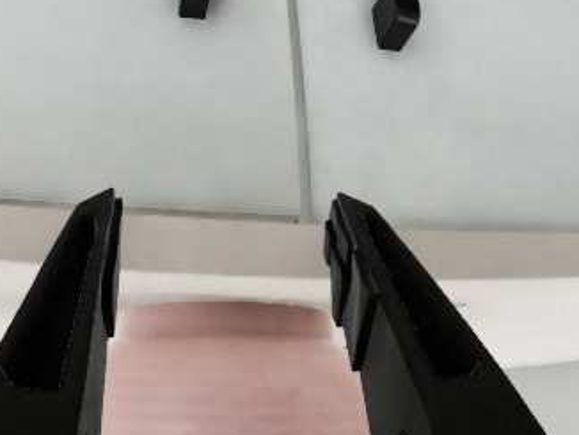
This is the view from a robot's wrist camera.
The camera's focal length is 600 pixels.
depth to the point at (203,364) ... 19 centimeters
camera range to the point at (93,116) ... 19 centimeters
the point at (402,284) z distance from camera ... 11 centimeters
the point at (70,258) camera range ... 10 centimeters
camera-nearest of the point at (118,419) and the point at (64,419) ... the point at (64,419)
the point at (199,402) depth from viewpoint ... 18 centimeters
